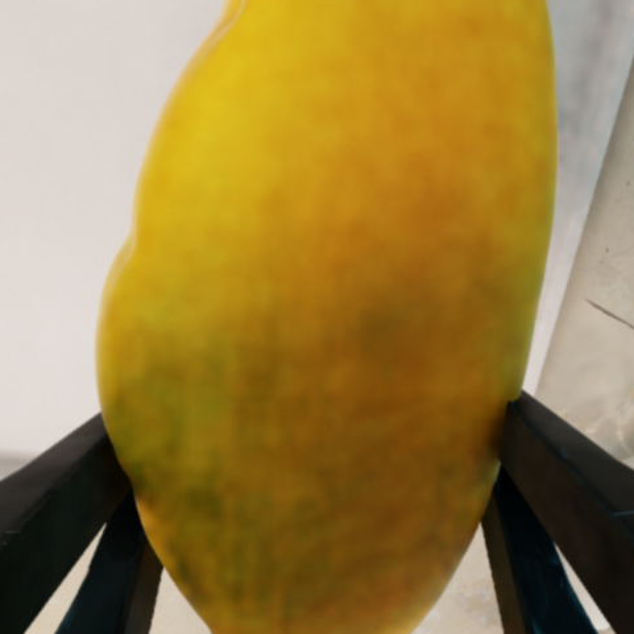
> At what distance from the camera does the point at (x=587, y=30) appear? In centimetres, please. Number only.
15.5
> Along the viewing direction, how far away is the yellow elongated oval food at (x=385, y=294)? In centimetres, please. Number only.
5.4
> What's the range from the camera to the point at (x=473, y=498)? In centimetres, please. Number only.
7.4
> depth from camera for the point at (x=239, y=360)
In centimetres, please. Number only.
5.3
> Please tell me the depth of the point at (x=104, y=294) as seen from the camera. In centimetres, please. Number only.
5.6
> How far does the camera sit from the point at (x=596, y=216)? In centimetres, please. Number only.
18.2
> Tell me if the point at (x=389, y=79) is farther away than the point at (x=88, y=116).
nope
